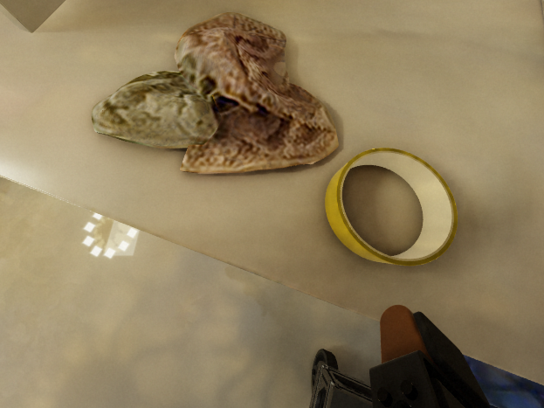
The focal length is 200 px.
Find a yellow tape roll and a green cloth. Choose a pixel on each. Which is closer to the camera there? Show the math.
Yellow tape roll: at (441, 239), depth ~ 13.0 cm
Green cloth: at (153, 104), depth ~ 15.1 cm
Comparison: 13.0 < 15.1
Closer: yellow tape roll
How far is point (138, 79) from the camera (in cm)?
16.4
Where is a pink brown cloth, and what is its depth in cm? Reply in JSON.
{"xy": [271, 137], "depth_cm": 16.2}
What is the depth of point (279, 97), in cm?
16.1
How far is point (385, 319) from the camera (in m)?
0.092
